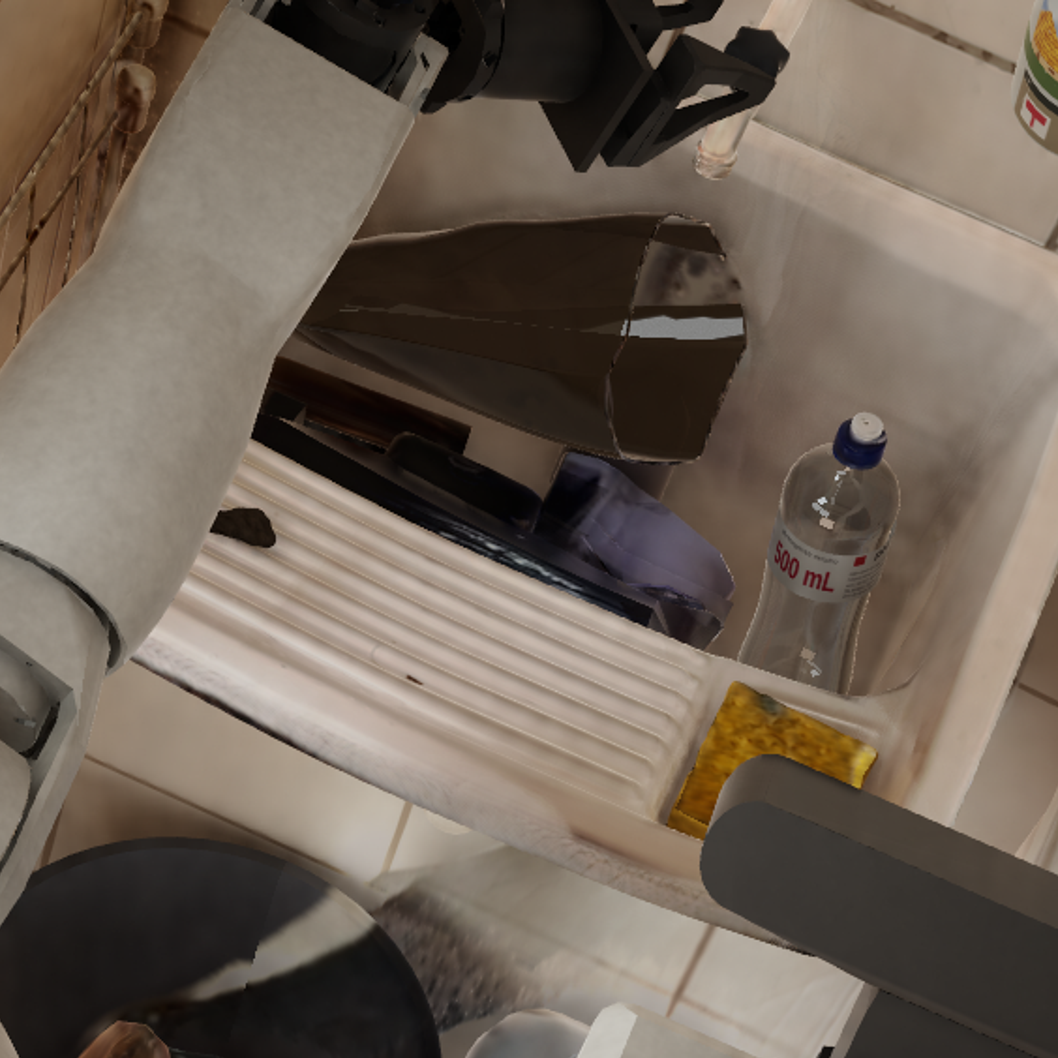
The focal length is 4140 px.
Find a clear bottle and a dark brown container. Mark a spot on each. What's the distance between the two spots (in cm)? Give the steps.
Clear bottle: pixel (815, 573), depth: about 211.3 cm
Dark brown container: pixel (565, 291), depth: about 215.1 cm
Offset in the image plane: about 19.4 cm
Depth offset = 215.1 - 211.3 = 3.8 cm
Total distance = sqrt(offset in the image plane^2 + depth offset^2) = sqrt(19.4^2 + 3.8^2) = 19.8 cm
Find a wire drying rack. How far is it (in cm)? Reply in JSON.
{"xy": [136, 19], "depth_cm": 218.9}
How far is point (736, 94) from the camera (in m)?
1.880
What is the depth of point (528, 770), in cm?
190.7
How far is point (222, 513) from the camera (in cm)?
197.9
